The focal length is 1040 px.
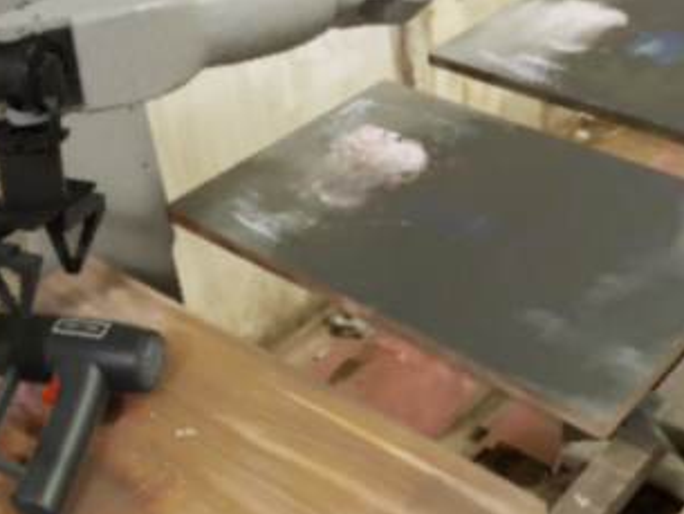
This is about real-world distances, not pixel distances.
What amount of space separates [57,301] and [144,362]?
0.218m

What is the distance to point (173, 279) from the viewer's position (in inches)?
53.86

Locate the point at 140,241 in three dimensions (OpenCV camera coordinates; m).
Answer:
(-0.249, -0.020, 1.301)

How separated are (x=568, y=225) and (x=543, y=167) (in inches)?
5.12

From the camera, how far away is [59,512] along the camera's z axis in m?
0.880

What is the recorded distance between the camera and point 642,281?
1.075m

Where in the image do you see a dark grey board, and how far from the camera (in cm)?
(617, 48), 152.3 cm

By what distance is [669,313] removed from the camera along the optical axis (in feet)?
3.380

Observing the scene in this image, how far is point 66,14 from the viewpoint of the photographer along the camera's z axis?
888mm

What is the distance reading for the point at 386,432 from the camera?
37.07 inches

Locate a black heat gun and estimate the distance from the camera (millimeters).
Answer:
(10, 351), 1000 millimeters

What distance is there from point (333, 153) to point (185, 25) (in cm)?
42.5

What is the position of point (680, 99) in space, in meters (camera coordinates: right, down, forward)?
(0.460, -0.213, 1.383)

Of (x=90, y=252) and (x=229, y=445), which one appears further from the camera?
(x=90, y=252)

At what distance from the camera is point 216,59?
0.989 metres

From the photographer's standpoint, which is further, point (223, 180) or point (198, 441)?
point (223, 180)

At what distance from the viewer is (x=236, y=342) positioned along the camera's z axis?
106.4 centimetres

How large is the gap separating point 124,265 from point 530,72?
24.96 inches

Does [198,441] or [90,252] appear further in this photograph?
[90,252]
